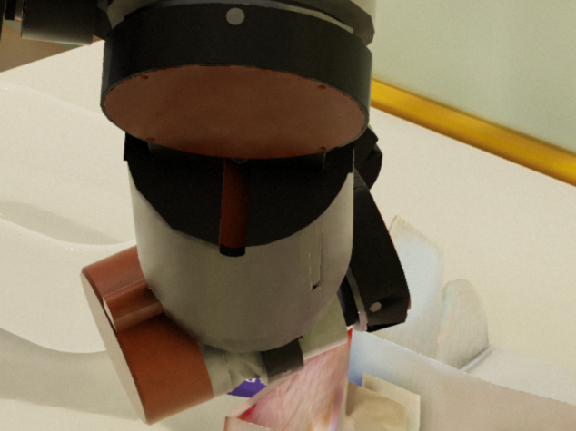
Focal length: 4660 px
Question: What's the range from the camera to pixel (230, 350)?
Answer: 2.32 m

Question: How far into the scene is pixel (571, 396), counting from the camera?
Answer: 2.72 m

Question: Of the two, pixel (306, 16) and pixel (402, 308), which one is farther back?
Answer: pixel (402, 308)

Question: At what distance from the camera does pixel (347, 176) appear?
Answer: 2.17 m

